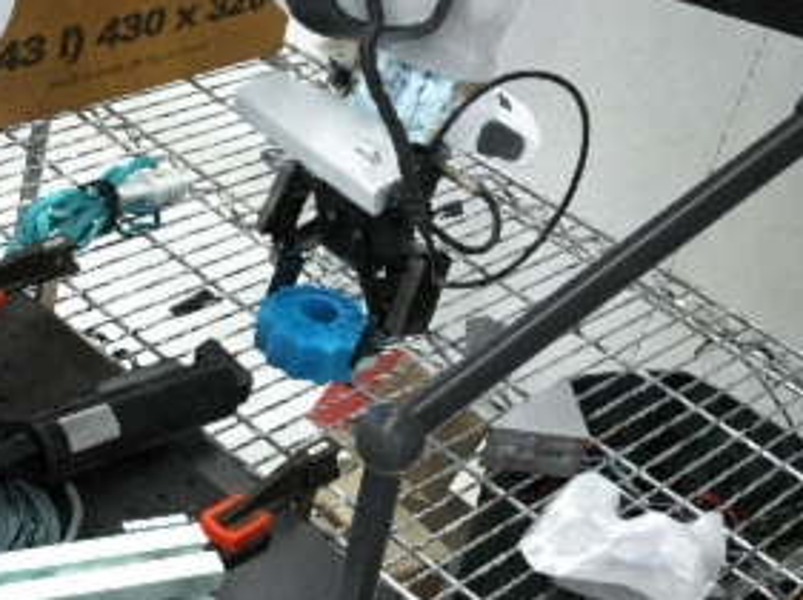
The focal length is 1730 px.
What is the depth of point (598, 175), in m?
2.303
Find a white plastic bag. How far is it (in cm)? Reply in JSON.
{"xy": [667, 555], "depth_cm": 111.6}
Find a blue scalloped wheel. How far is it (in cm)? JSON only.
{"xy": [290, 332], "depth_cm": 117.4}
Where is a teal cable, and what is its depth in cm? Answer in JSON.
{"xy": [78, 204], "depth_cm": 135.1}
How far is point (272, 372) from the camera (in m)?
2.498
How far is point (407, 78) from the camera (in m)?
1.078
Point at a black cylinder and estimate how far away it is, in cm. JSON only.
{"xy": [170, 384], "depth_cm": 109.2}
